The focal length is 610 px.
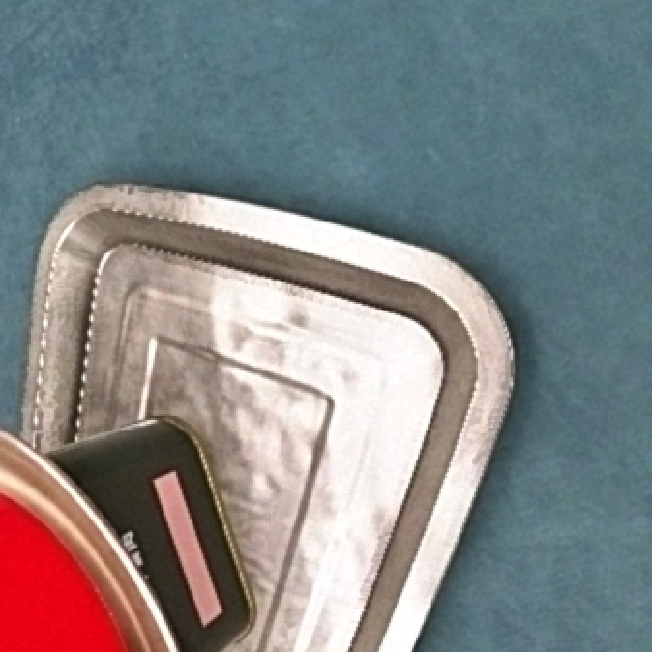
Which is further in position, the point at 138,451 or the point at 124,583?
the point at 138,451

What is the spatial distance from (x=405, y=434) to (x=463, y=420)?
0.091ft

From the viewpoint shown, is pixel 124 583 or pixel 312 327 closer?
pixel 124 583

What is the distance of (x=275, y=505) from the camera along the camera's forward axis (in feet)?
0.714

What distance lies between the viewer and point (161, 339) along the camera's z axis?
9.09 inches

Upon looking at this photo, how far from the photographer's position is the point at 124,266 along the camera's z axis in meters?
0.236

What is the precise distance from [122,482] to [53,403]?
3.28 inches

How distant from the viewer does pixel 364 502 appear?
0.670ft

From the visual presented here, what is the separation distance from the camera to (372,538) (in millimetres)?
203

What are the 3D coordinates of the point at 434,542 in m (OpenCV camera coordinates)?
(0.035, 0.065, 0.179)

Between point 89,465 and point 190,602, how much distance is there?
0.060 meters

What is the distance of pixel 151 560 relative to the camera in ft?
0.590

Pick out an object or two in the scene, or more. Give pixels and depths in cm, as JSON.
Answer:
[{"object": "round metal plate", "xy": [24, 478], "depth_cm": 13.7}]

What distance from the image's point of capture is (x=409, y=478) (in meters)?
0.198

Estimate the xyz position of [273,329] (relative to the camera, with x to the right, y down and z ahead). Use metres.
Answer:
(-0.018, 0.001, 0.212)

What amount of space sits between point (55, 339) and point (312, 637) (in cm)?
16.0

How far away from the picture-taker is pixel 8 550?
12.0 cm
